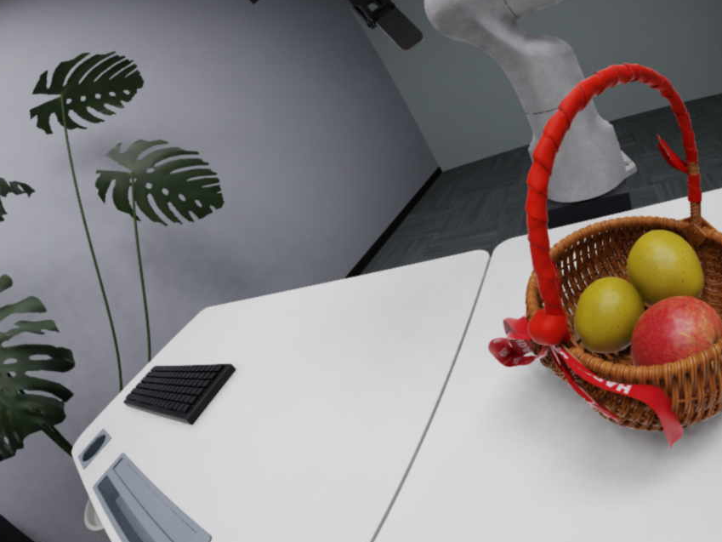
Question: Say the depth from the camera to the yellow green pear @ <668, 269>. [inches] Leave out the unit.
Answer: 7.8

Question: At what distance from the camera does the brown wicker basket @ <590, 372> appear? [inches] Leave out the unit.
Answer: 6.5

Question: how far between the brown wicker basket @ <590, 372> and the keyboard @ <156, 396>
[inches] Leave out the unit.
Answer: 28.3

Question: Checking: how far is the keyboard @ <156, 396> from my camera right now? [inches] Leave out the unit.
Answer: 24.6

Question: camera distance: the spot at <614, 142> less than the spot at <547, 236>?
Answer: nope

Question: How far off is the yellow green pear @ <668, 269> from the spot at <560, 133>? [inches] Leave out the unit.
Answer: 5.8

